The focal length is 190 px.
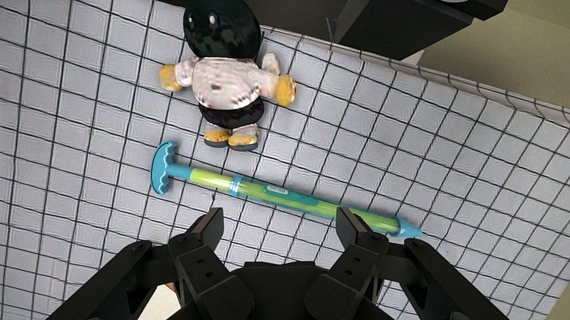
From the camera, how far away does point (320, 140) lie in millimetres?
288

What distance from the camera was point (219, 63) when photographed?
21.6cm

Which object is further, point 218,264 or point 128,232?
point 128,232

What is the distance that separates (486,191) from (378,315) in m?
0.392

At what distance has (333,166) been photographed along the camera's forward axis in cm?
29.6

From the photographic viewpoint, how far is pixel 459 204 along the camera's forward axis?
0.315 m

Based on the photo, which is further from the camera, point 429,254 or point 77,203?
point 77,203

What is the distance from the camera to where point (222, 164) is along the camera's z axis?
290 millimetres

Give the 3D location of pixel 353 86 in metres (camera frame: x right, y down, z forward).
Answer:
(0.098, -0.105, 0.275)

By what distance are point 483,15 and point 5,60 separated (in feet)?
2.109

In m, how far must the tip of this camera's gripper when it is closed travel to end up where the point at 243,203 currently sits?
0.166

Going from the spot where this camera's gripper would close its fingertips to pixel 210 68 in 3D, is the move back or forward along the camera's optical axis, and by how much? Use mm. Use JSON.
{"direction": "forward", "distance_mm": 65}

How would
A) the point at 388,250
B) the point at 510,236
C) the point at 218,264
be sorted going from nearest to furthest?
the point at 218,264
the point at 388,250
the point at 510,236

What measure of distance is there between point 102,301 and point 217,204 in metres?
0.244

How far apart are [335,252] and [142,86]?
1.277 ft

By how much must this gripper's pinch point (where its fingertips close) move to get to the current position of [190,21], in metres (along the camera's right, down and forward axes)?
(-0.093, -0.186, 0.045)

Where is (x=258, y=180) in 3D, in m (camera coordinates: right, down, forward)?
(-0.041, 0.032, 0.296)

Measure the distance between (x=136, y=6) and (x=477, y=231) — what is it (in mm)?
618

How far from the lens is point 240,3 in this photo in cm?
20.0

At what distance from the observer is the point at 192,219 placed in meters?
0.305

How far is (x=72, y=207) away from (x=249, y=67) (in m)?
0.347

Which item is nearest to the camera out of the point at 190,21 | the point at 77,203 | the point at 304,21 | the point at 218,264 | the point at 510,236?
the point at 218,264

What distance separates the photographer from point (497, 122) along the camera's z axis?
0.291 meters

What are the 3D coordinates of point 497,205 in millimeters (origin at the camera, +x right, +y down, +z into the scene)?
(354, 75, 317)

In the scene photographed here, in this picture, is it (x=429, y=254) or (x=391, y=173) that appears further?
(x=391, y=173)

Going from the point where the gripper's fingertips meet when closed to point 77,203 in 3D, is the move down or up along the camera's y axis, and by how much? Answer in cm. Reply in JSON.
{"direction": "down", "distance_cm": 2.4}

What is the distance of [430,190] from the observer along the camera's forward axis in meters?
0.308
